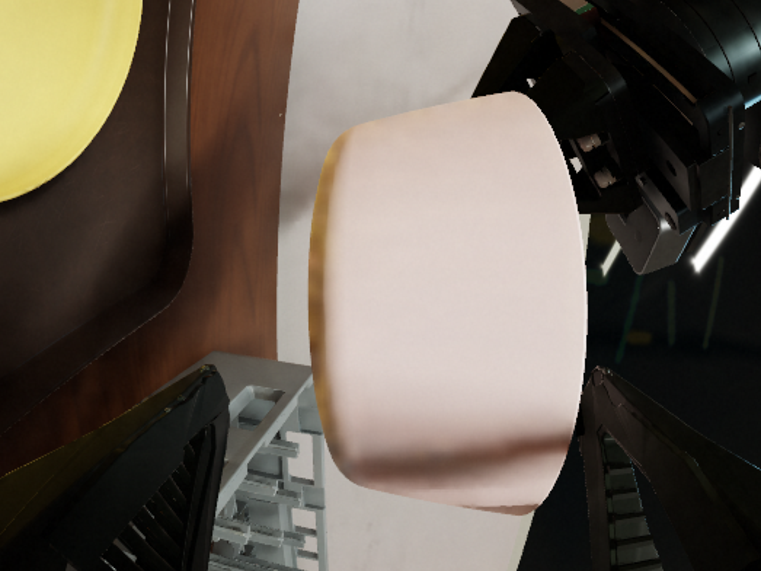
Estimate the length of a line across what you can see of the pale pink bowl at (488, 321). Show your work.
Real span ~ 4.8 cm
Opposite edges: (308, 303), (586, 303)
Apparent span = 586 - 308 = 278 px
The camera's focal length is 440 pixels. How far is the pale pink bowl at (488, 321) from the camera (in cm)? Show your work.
Distance = focal length * real span / apparent span = 440 * 4.8 / 278 = 7.6 cm
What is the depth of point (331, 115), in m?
0.466
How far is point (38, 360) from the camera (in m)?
0.164
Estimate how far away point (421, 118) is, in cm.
8.9
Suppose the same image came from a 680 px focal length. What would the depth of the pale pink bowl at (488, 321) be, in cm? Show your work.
Distance = focal length * real span / apparent span = 680 * 4.8 / 278 = 11.7 cm
